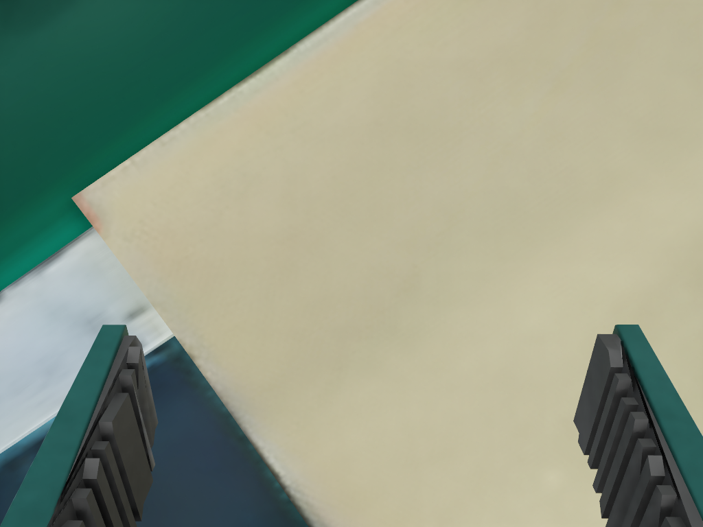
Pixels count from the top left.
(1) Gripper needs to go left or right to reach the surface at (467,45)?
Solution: Right
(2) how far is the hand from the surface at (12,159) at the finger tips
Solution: Roughly 20 centimetres
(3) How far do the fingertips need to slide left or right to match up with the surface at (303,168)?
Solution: 2 centimetres left
